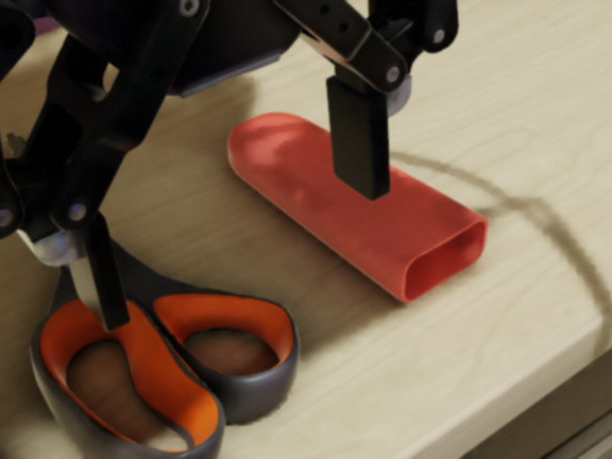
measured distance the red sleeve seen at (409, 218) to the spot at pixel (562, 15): 0.221 metres
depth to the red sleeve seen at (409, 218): 0.325 metres
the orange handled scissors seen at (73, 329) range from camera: 0.303 metres
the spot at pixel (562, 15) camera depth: 0.490 metres
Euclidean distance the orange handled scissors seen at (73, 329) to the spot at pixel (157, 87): 0.114 metres
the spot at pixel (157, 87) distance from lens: 0.220 metres
